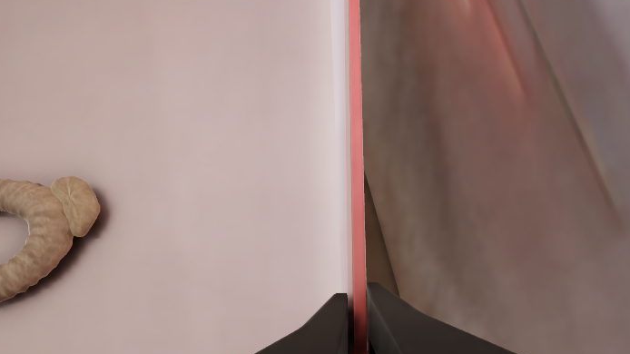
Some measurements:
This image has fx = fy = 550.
### Give me the range from the camera to the spot at pixel (x=371, y=83). Tell me briefly.
58.8cm from the camera.

### How far away from the viewer does the tan ridged ring at pixel (x=63, y=197) sit? Tell me briefly.
Maybe 23.9cm.

### From where this photo was taken, how far away is the spot at pixel (x=585, y=10)? Tell me briefly.
Approximately 17.9cm.

### Give the depth of the spot at pixel (x=276, y=50) relative to the camera. Tell me briefly.
28.9cm or so.

### what depth is the spot at pixel (x=29, y=172) at
Tell me briefly.
About 26.4cm from the camera.

### Camera-to-spot at pixel (x=555, y=163) range? Answer in a sentence.
The depth is 22.0cm.

